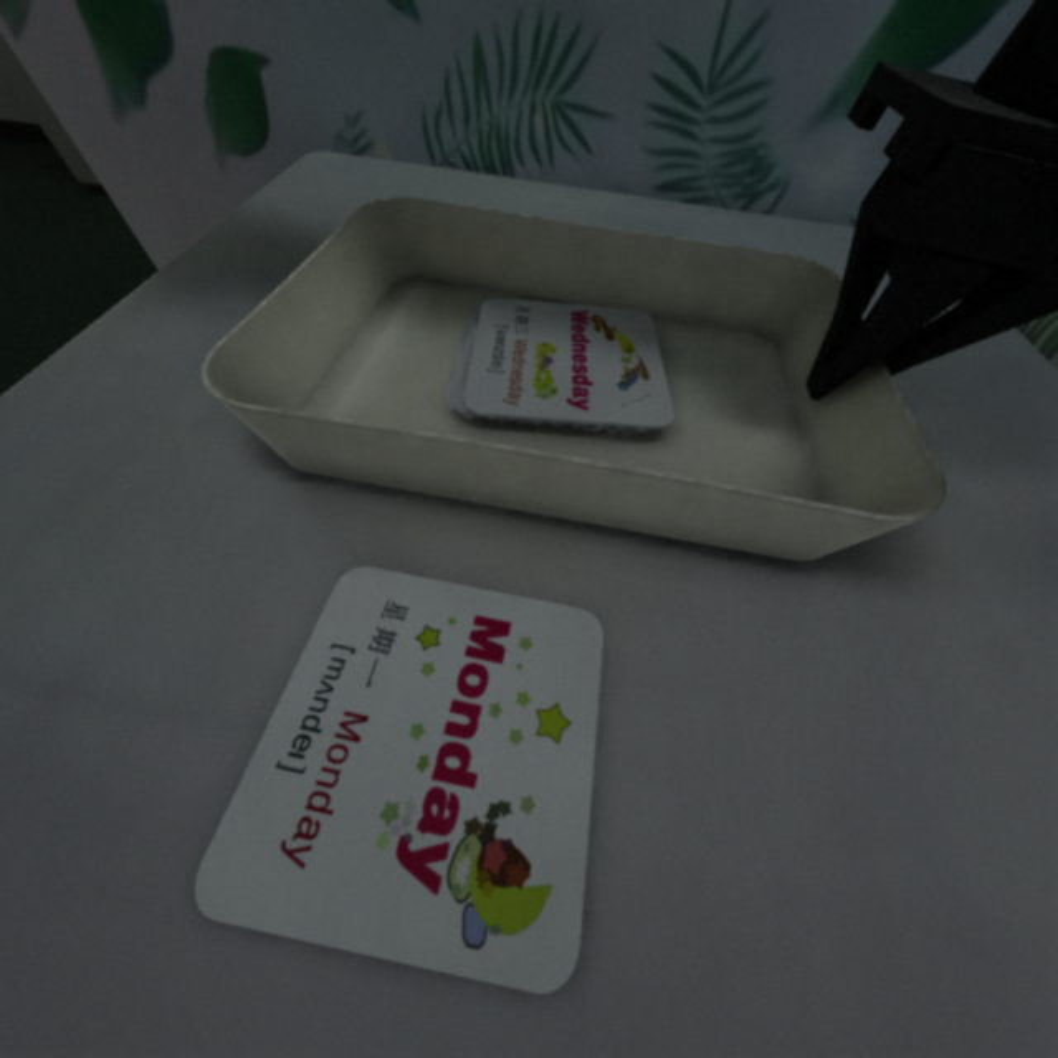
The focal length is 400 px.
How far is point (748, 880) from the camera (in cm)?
11.0
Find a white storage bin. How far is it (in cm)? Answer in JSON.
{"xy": [729, 364], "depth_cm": 22.9}
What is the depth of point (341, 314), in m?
0.21
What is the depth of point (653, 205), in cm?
36.5
